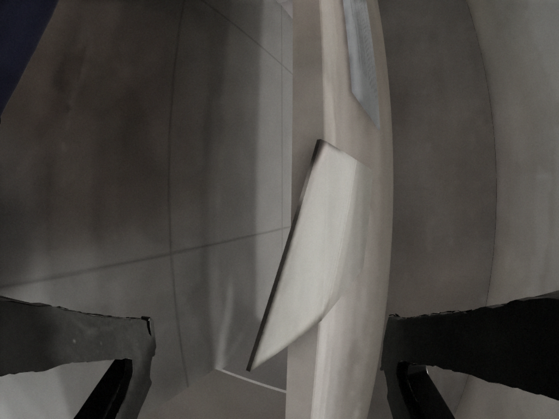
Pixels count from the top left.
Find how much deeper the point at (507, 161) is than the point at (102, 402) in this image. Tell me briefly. Close to 325 millimetres.
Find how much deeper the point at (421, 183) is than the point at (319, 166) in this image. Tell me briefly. Close to 398 millimetres.
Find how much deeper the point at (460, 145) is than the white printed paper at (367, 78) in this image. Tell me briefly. Close to 249 millimetres.
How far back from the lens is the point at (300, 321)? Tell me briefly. About 95 millimetres from the camera.
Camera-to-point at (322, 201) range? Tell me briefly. I'd say 105 millimetres.
